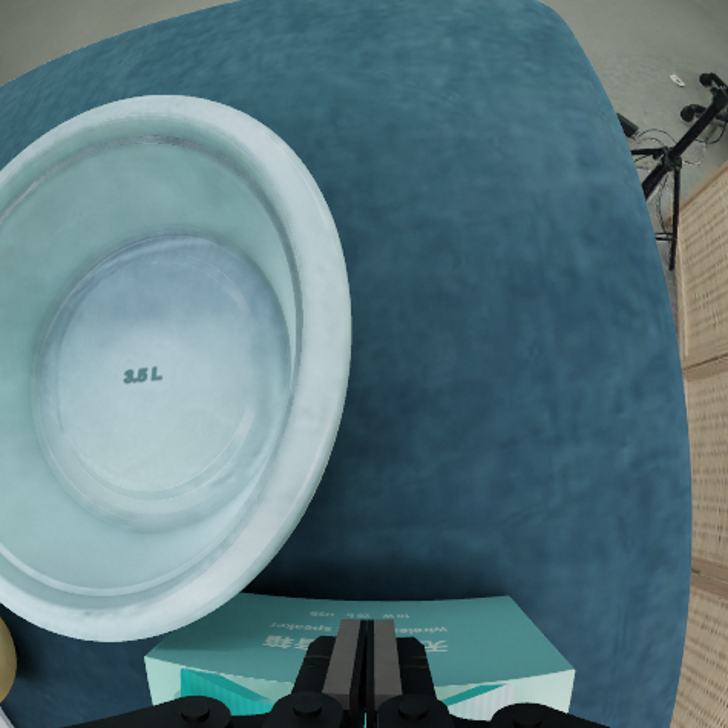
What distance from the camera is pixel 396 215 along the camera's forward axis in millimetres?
250

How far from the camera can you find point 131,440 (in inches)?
8.89

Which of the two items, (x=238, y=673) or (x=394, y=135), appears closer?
(x=238, y=673)

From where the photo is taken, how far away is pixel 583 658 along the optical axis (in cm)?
19.5

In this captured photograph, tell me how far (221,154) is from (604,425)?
0.25 metres

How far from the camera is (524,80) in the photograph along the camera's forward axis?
0.27 m

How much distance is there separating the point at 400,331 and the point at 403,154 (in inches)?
4.83

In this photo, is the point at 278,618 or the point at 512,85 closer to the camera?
the point at 278,618

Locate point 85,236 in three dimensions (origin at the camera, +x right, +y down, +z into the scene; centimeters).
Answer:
(-18.2, -8.2, 23.0)

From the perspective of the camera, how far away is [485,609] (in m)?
0.19

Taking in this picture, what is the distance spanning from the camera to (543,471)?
0.718 feet

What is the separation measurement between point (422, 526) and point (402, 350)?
97mm

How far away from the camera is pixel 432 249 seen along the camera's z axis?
24.5 centimetres

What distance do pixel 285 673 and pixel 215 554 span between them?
5.3cm

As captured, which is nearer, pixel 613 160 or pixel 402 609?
pixel 402 609

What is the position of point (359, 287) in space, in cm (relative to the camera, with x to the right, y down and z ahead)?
(-0.3, -4.4, 24.2)

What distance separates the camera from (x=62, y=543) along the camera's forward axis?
17.4 cm
